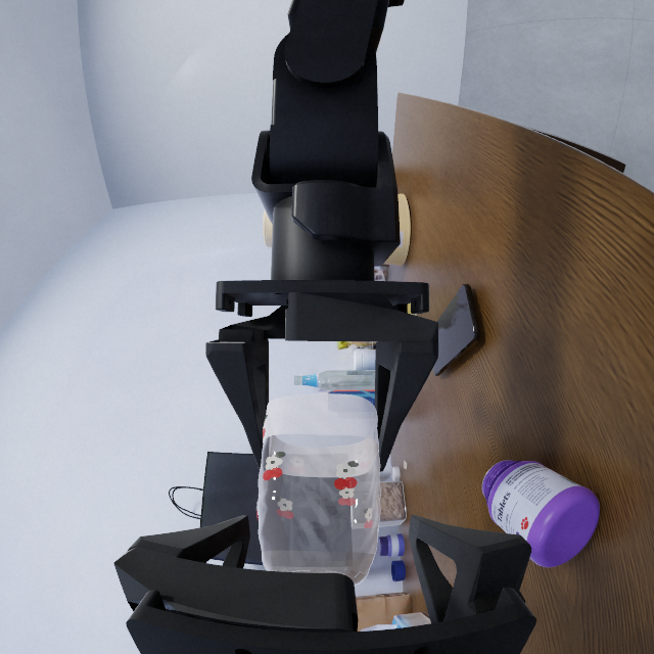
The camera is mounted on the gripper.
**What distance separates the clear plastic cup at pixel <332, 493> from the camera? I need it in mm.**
134 mm

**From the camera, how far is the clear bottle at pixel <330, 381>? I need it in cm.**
92.9 cm

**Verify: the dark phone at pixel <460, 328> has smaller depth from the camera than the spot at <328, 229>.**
no

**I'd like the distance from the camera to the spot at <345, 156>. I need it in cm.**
15.4 cm

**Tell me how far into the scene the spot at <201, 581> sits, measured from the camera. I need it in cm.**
6.6 cm

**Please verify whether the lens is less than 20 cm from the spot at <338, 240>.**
yes

